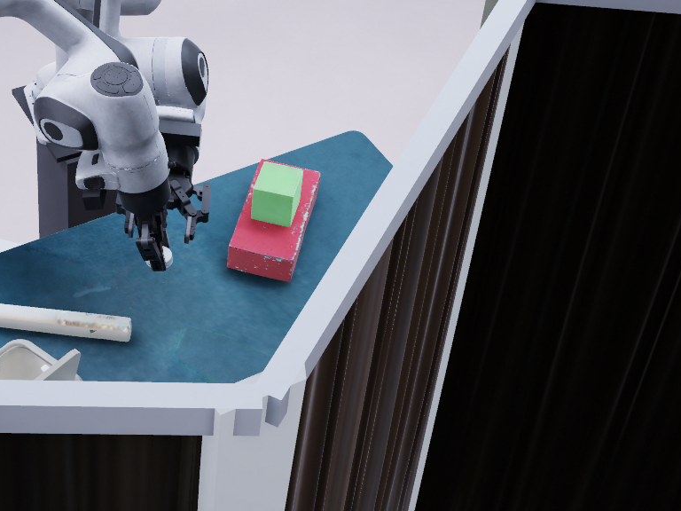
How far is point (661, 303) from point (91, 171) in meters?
0.833

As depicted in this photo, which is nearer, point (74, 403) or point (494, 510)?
point (74, 403)

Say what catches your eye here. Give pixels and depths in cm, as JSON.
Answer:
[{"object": "long white cylinder", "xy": [112, 327], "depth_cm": 264.7}, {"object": "green cube", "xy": [283, 192], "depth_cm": 277.9}]

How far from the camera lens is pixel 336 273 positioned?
135.0 centimetres

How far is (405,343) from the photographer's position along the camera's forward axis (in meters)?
1.751

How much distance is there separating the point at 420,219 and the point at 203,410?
0.420m

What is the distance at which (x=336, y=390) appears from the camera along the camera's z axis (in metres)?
1.509

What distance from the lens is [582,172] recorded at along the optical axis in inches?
73.75

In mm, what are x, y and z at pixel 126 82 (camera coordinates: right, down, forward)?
(-289, -233, 2279)

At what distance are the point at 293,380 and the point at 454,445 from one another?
0.986 meters

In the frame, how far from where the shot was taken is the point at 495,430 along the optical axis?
2198mm

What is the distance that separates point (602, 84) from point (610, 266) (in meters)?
0.284

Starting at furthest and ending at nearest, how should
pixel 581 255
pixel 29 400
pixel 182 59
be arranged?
pixel 182 59, pixel 581 255, pixel 29 400

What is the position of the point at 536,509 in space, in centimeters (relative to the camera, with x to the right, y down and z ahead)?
(27.1, 35.1, 232.7)

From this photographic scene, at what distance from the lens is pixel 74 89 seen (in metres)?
2.307

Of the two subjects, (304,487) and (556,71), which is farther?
(556,71)

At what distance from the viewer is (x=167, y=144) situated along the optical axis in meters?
2.588

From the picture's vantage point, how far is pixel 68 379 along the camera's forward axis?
7.774 ft
